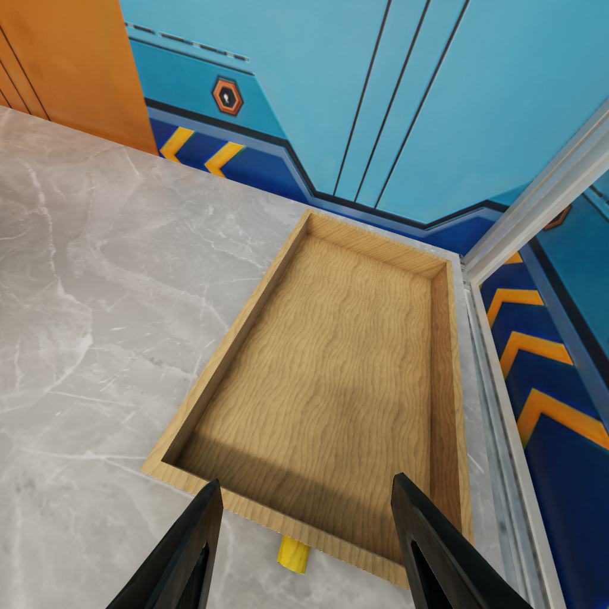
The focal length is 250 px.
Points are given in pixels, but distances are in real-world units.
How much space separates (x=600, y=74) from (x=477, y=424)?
1.257 ft

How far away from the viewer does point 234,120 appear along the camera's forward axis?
37.0cm

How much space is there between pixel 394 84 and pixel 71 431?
47.1cm

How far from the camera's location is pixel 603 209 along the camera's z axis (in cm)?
26.7

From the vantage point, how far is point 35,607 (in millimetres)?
134

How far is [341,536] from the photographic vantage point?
0.17 meters

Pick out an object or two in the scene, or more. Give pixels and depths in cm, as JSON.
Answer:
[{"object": "box", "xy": [263, 411], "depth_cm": 20.9}]

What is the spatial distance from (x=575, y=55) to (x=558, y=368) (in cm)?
32.2

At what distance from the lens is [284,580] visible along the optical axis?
0.16 m

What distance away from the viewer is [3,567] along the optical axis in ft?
0.46

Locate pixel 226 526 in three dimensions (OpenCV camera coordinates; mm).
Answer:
(-52, 150, 167)

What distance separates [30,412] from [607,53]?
0.61m

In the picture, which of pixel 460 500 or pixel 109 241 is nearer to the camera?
pixel 460 500

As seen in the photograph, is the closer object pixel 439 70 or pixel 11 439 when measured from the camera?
pixel 11 439

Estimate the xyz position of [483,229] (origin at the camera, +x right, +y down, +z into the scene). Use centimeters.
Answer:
(29.1, -12.3, 40.3)

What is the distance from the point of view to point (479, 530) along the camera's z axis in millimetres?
191

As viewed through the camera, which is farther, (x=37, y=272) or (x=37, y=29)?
(x=37, y=29)

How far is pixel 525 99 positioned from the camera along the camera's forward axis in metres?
0.28
